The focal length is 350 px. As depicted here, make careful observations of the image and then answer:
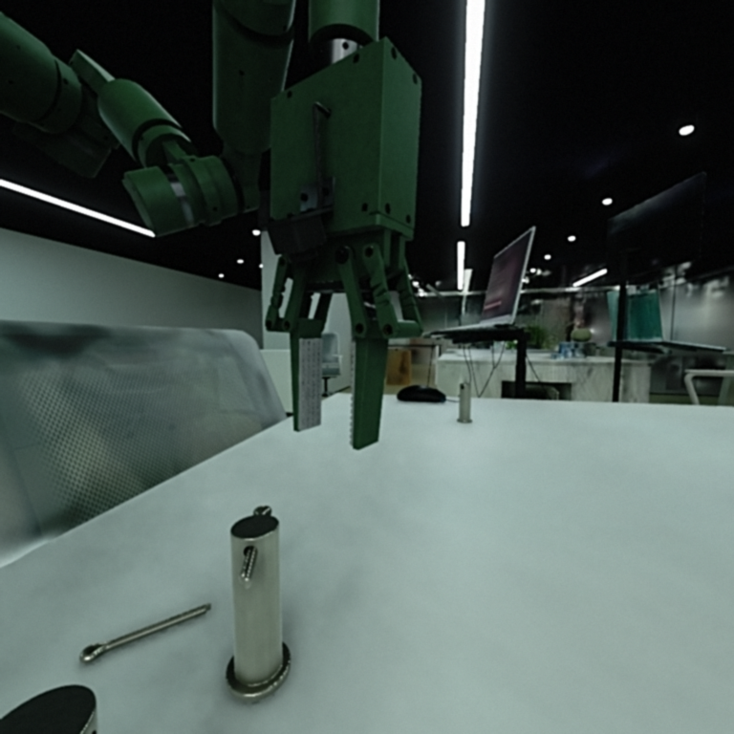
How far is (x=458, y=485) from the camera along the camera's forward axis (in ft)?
1.106

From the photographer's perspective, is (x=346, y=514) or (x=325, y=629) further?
(x=346, y=514)

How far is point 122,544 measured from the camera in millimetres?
242

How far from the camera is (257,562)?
135mm

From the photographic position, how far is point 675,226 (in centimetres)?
144.2

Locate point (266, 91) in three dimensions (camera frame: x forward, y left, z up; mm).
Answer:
(307, 89, 245)

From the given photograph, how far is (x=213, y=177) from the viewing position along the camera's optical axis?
0.402 metres

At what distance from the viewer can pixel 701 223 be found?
1343 millimetres

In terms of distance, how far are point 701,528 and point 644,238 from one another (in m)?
1.843

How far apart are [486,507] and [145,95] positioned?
2.152 feet

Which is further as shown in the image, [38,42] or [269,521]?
[38,42]

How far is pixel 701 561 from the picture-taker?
0.731 ft

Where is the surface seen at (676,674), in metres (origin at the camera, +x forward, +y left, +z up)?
(0.148, -0.132, -0.131)

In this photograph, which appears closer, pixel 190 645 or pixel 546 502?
pixel 190 645

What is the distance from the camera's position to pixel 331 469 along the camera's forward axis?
37.9 cm

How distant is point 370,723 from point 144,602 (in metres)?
0.136

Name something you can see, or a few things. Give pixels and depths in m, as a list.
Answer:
- teal rectangular panel [642, 321]: 1.619 m
- silver metal pin [261, 678]: 0.139 m
- silver cotter pin [151, 629]: 0.166 m
- black computer mouse [418, 391]: 0.769 m

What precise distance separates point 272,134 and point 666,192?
193.4cm
